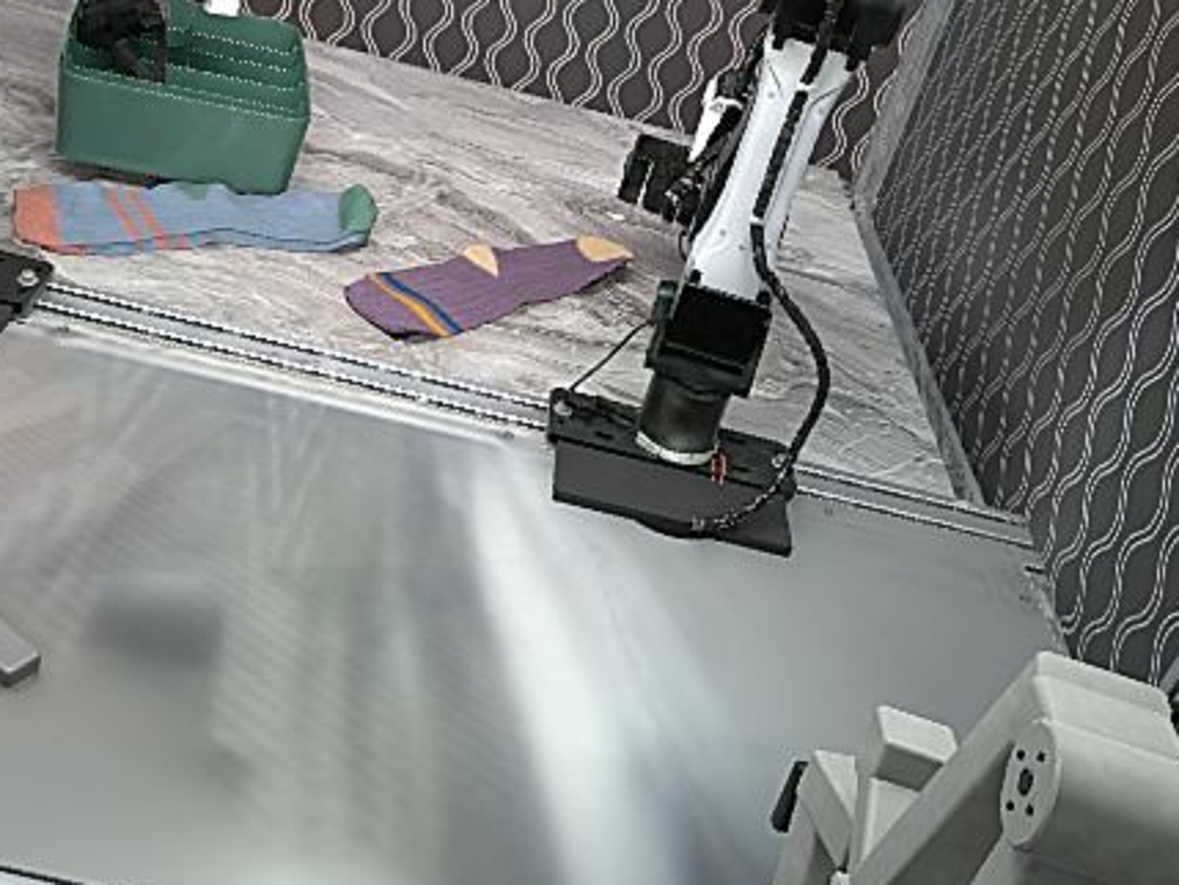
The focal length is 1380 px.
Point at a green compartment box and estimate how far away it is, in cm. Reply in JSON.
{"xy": [223, 114], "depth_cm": 125.3}
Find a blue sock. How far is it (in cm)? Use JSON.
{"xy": [108, 218], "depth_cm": 121.7}
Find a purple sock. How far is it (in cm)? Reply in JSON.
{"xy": [432, 289], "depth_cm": 124.0}
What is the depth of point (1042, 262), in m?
1.199
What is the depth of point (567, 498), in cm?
100.7
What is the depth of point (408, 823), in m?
0.732
